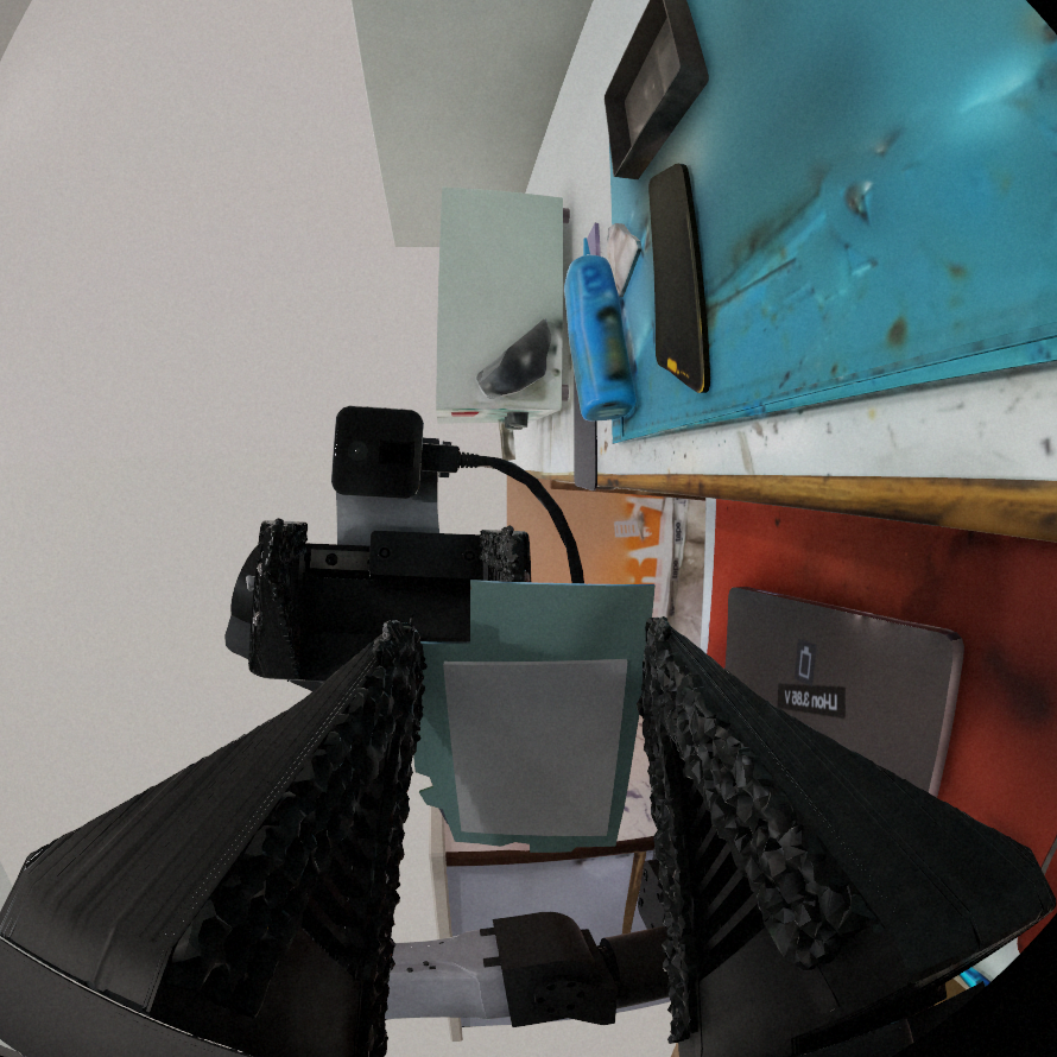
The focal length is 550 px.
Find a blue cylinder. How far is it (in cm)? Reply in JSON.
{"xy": [601, 375], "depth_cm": 35.4}
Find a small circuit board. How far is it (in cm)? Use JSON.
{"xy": [520, 736], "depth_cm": 10.3}
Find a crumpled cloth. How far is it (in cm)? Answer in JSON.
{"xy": [622, 241], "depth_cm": 35.4}
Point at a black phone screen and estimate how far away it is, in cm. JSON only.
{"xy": [673, 252], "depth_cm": 27.5}
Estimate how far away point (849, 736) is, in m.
0.190
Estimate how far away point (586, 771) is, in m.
0.104
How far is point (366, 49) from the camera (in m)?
0.450
